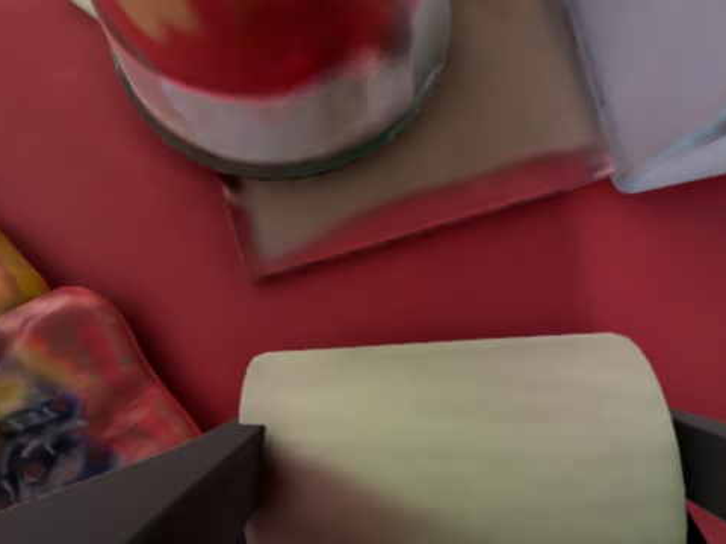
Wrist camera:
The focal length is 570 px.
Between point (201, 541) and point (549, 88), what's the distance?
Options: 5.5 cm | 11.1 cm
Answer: 11.1 cm
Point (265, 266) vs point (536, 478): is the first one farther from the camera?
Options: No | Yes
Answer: Yes
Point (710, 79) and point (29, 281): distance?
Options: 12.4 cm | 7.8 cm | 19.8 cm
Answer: 12.4 cm
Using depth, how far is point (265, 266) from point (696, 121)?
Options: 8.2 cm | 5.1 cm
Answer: 8.2 cm
